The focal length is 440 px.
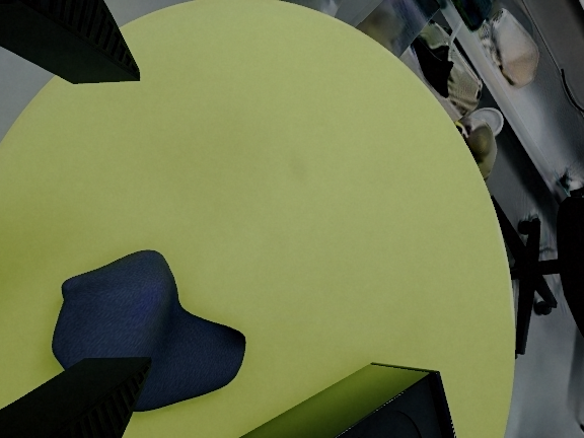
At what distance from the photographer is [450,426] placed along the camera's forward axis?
1.209 ft

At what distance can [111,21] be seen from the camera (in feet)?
0.517

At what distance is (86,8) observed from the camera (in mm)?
144

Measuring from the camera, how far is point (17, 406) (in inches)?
5.49

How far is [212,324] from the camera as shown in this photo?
33.4 centimetres

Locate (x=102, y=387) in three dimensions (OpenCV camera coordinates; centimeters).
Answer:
(-6.2, 5.5, 15.0)

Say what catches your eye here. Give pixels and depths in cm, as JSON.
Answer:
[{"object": "dark blue cloth", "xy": [104, 314], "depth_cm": 26.1}]

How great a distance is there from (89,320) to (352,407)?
0.206 m

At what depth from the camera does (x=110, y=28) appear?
0.521ft

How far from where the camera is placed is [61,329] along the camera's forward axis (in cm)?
26.2

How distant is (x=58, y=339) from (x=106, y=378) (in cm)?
12.6

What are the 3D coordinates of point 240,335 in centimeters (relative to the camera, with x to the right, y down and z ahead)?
(-3.9, 9.1, 35.0)

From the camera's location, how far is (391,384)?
37.1cm

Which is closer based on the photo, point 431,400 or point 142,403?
point 142,403

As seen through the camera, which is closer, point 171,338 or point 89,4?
point 89,4

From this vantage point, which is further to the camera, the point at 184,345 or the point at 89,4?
the point at 184,345

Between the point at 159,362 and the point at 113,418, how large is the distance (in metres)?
0.149

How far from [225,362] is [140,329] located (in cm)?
8.0
